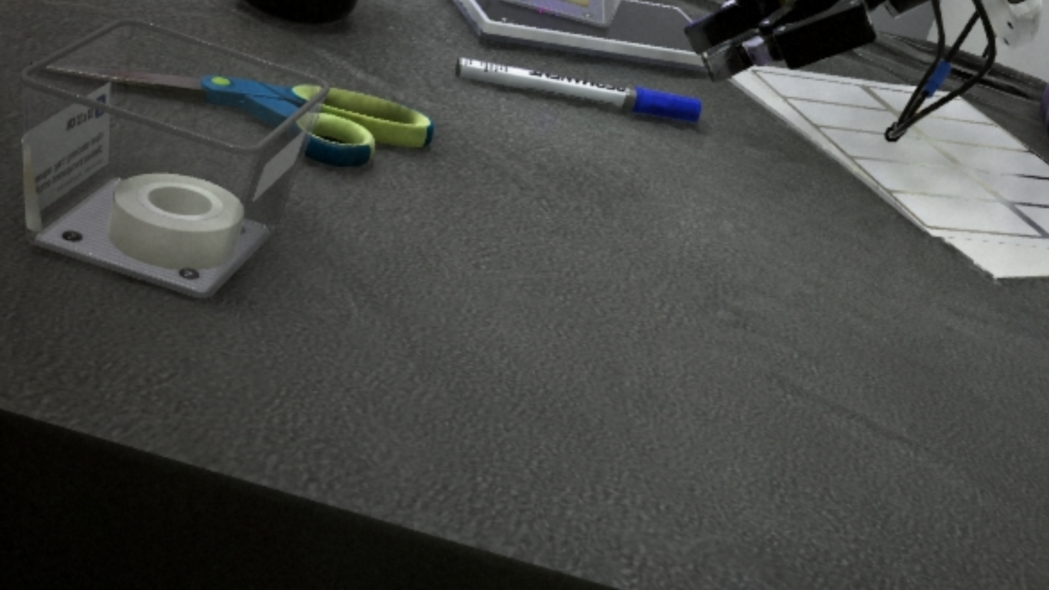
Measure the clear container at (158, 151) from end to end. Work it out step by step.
True size ≈ 11.9 cm
Endpoints: (21, 111), (288, 197)
Size in the image = sqrt((288 - 21)^2 + (197 - 111)^2) = 281 px
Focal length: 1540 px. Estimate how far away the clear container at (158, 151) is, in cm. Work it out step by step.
Depth = focal length * true size / size in the image = 1540 * 11.9 / 281 = 65.2 cm
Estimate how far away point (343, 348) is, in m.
0.64
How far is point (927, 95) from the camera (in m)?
1.09
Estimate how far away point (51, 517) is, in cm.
55.6
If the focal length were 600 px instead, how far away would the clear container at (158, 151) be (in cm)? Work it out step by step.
Depth = focal length * true size / size in the image = 600 * 11.9 / 281 = 25.4 cm
